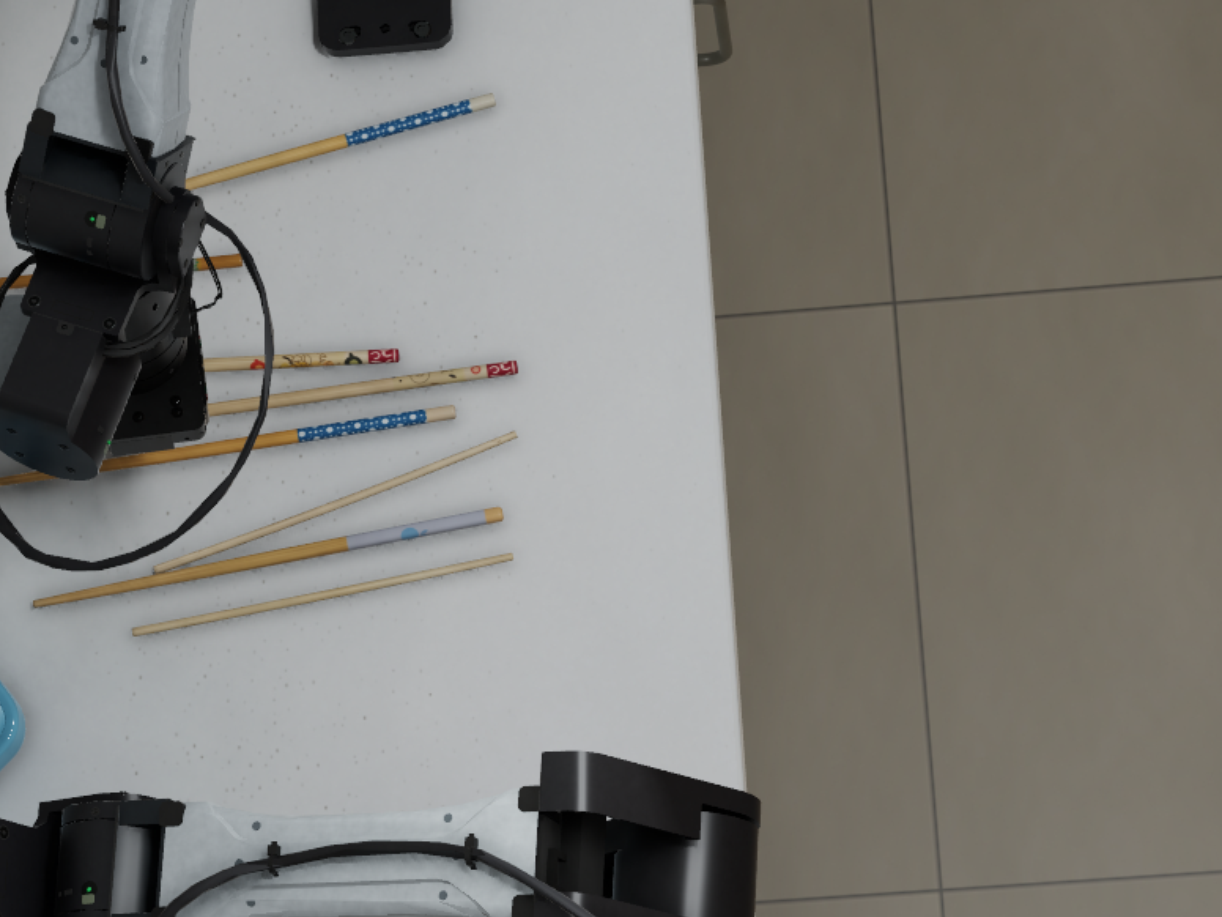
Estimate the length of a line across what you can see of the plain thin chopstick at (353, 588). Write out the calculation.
Actual size ≈ 19.7 cm
Endpoints: (132, 632), (513, 557)
Size in pixels = √((513 - 132)² + (632 - 557)²) = 388 px
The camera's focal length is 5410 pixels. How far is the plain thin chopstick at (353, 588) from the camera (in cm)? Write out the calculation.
Distance from the camera = focal length · actual size / size in pixels = 5410 · 19.7 / 388 = 274.7 cm
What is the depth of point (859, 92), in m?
3.655
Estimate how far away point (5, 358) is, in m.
2.647
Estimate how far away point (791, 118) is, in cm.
365.6
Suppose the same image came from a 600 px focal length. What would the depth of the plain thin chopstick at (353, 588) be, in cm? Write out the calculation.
Distance from the camera = focal length · actual size / size in pixels = 600 · 19.7 / 388 = 30.5 cm
